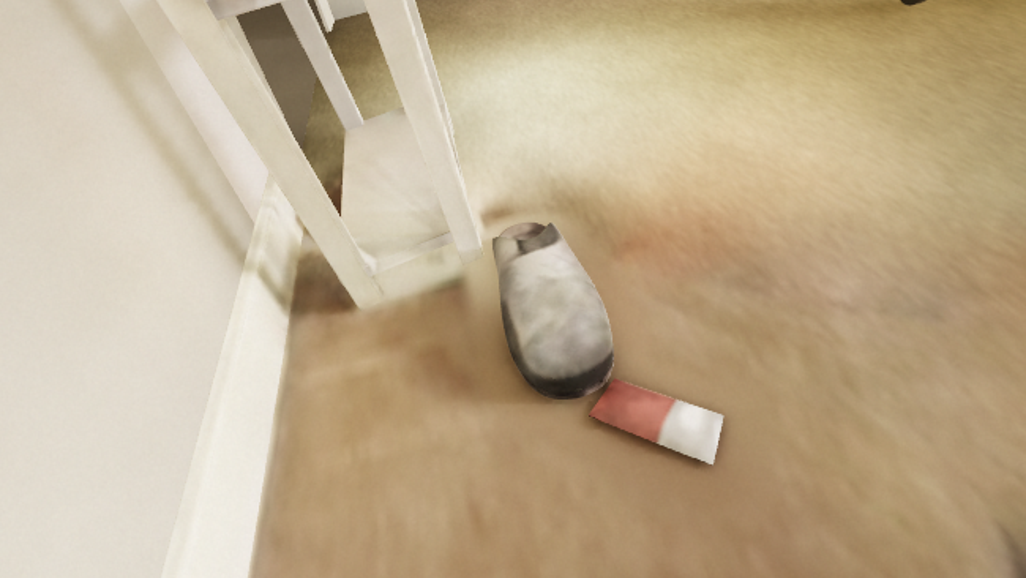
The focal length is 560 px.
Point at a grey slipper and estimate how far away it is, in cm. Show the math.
Location: (546, 343)
Opposite edges: (502, 320), (601, 300)
Size in pixels = √((601 − 502)² + (320 − 300)²) = 101 px
True size ≈ 10.5 cm
Distance = focal length × true size / size in pixels = 560 × 10.5 / 101 = 58.2 cm
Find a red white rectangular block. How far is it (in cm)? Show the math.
Location: (670, 428)
Opposite edges: (603, 394), (718, 440)
Size in pixels = √((718 − 603)² + (440 − 394)²) = 124 px
True size ≈ 11.0 cm
Distance = focal length × true size / size in pixels = 560 × 11.0 / 124 = 49.7 cm
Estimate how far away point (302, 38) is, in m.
0.819
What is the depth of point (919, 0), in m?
0.973
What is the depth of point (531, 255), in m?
0.603
